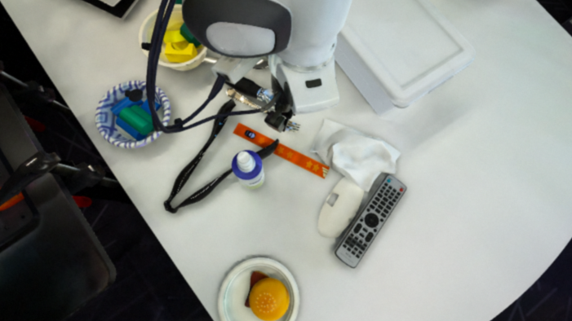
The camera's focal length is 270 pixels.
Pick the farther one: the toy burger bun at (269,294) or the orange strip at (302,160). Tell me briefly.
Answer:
The orange strip, it's more distant.
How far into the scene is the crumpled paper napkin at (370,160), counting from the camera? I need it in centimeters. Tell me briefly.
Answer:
Depth: 59.1 centimeters.
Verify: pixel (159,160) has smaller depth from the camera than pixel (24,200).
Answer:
no
